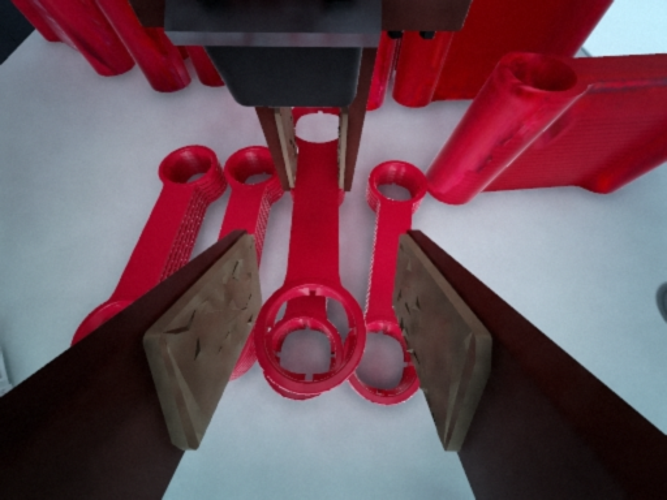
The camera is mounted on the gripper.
Is the point at (486, 465) more in the foreground than the flat red bar at pixel (314, 159)? Reply YES or NO.
YES

Is the point at (645, 63) more in the foreground than the point at (42, 20)? Reply YES or NO.
YES

Is the point at (327, 284) more in the foreground than the point at (390, 276)? Reply YES or NO.
YES

